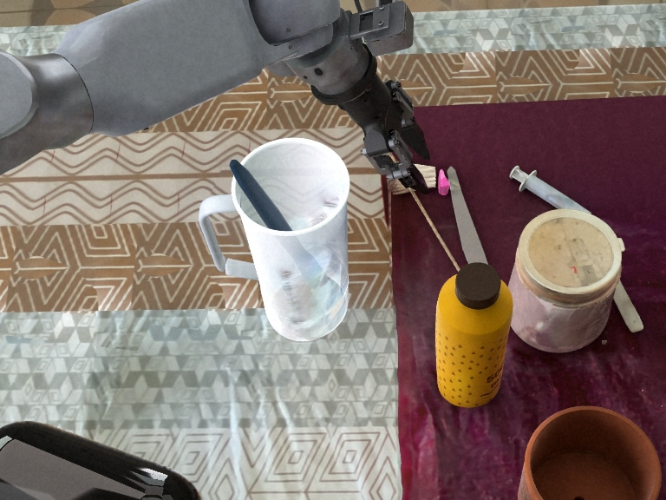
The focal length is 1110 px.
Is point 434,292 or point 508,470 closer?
point 508,470

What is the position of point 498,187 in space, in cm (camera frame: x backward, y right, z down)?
(-125.4, 18.6, -7.1)

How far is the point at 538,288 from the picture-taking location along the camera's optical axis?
1.061m

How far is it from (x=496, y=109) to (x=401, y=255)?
231 millimetres

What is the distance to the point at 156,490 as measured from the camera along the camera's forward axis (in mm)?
376

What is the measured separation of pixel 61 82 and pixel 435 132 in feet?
1.845

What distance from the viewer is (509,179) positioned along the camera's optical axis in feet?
4.131

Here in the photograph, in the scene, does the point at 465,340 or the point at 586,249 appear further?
the point at 586,249

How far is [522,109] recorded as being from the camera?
131.1 centimetres

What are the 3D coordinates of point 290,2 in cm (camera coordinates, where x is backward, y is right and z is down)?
(-98.6, -3.8, -22.0)

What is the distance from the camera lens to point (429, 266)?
1204mm

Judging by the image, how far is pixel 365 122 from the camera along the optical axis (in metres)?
1.141

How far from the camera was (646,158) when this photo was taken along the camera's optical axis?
4.145 feet

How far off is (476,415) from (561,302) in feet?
0.467

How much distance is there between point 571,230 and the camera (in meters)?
1.083

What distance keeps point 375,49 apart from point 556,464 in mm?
434

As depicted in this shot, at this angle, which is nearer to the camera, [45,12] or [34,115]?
[34,115]
